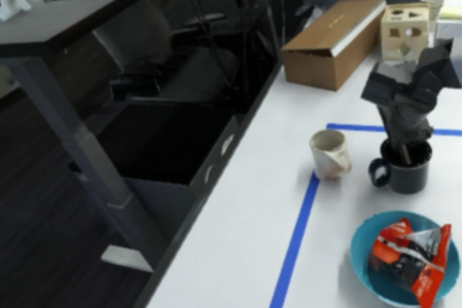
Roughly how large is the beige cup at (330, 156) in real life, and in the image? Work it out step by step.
Physical span: about 12.1 cm
Edges: (326, 129), (335, 180)
Span in the image = sqrt((335 - 326)^2 + (180 - 129)^2) = 52 px
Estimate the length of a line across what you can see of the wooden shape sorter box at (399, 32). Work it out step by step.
Physical span: about 14.4 cm
Edges: (381, 32), (429, 32)
Span in the image = 429 - 381 = 48 px
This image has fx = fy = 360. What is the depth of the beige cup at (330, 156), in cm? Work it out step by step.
Depth = focal length * physical span / span in the image = 360 * 12.1 / 52 = 83.8 cm
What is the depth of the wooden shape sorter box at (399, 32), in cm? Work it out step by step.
Depth = focal length * physical span / span in the image = 360 * 14.4 / 48 = 108.0 cm
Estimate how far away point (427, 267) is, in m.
0.535
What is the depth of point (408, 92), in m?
0.605
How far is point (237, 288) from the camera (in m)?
0.686
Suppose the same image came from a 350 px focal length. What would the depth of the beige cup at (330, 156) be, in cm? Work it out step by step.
Depth = focal length * physical span / span in the image = 350 * 12.1 / 52 = 81.4 cm
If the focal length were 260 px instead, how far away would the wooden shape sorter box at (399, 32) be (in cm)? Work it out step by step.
Depth = focal length * physical span / span in the image = 260 * 14.4 / 48 = 78.0 cm
